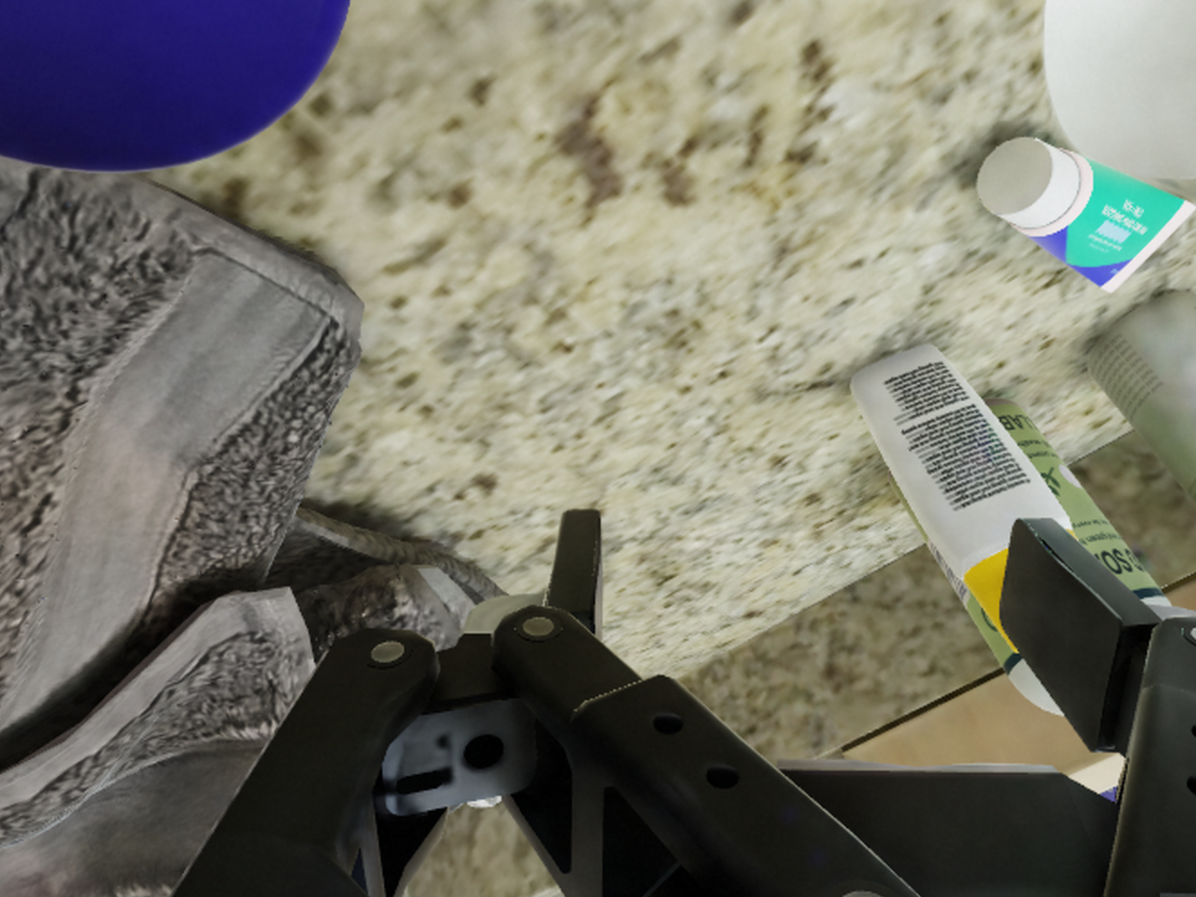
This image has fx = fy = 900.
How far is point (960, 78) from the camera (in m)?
0.248
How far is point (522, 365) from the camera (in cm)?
28.2
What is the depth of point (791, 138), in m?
0.245
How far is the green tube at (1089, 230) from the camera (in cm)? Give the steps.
Actual size: about 3.4 cm
Endpoints: (1066, 264), (1129, 175)
Size in pixels = sqrt((1129 - 1066)^2 + (264 - 175)^2) = 109 px
Distance = focal length * actual size / size in pixels = 900 * 3.4 / 109 = 28.1 cm
